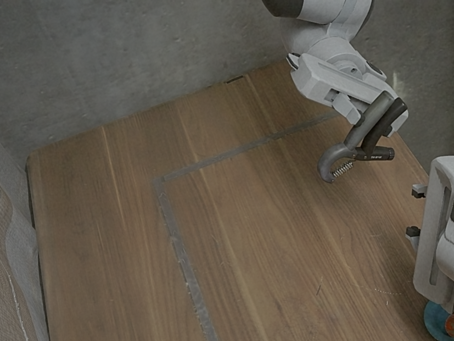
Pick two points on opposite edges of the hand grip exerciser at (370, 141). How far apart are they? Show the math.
Physical size ≈ 15.4 cm
Opposite edges: (331, 183), (406, 105)
Size in pixels = √((406 - 331)² + (183 - 105)²) = 108 px
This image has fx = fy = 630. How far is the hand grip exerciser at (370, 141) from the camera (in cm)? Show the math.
Distance from the camera = focal length · physical size / size in pixels = 630 · 15.4 / 108 = 89.8 cm
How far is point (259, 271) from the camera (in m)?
1.11
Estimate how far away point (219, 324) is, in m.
1.05
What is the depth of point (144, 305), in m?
1.10
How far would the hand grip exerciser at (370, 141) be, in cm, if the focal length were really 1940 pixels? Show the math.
Distance from the camera = focal length · physical size / size in pixels = 1940 · 15.4 / 108 = 276.6 cm
